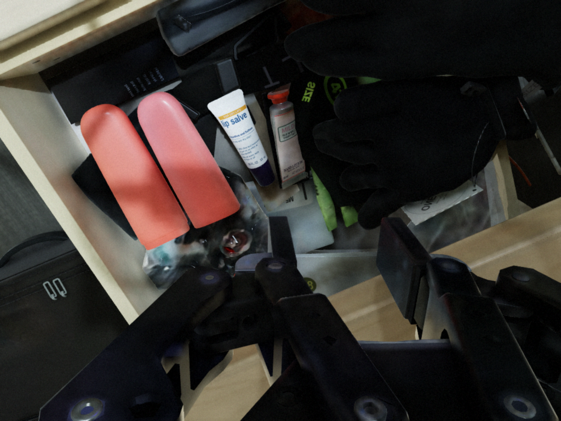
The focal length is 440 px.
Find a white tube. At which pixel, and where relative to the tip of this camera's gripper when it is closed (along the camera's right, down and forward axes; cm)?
(229, 115), offset (-6.0, -8.4, 16.3)

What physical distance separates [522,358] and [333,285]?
337 millimetres

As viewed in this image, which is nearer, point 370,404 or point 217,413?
point 370,404

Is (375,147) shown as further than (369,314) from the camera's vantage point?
Yes

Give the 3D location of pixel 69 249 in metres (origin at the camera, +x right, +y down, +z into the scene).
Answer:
(-0.402, 0.075, 0.832)

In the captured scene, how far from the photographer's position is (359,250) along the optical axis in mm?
436

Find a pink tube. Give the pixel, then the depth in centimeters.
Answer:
[293,156], 37.0 centimeters

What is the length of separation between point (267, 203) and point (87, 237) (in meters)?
0.15

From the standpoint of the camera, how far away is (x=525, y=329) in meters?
0.12

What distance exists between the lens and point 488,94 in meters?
0.28

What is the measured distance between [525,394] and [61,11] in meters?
0.28

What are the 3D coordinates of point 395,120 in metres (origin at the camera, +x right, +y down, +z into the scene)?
(0.079, -0.062, 0.299)

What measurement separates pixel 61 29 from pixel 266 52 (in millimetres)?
136

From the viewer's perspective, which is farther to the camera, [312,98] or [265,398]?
[312,98]

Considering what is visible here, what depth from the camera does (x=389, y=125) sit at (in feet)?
0.99

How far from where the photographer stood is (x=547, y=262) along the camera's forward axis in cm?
21.5

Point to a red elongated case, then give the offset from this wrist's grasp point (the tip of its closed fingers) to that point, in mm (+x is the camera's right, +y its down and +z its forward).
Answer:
(115, 138), offset (-145, -66, 158)

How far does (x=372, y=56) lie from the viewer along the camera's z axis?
28.2 cm

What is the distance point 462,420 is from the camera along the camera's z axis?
0.08 m

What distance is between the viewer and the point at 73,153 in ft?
1.19
